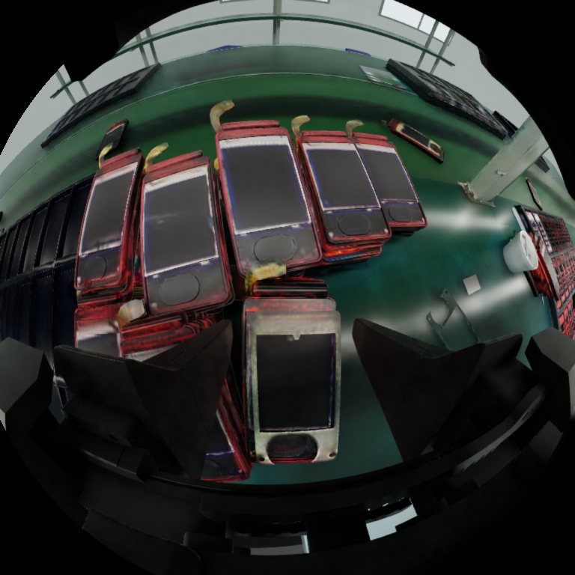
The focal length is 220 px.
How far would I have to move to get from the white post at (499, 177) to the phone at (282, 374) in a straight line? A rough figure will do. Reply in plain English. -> It's about 39 cm.
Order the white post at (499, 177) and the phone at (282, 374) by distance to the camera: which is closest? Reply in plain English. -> The phone, it seems.
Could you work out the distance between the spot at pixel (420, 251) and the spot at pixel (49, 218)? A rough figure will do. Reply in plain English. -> approx 50 cm
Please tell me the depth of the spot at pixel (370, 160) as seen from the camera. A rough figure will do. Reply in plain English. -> Somewhere near 17 cm.
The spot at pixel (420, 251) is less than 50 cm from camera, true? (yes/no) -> yes
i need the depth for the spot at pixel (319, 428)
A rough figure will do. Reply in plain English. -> 11 cm from the camera.
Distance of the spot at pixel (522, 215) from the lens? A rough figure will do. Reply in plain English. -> The camera is 25 cm from the spot at pixel (522, 215).
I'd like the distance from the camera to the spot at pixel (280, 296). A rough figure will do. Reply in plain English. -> 12 cm or so.
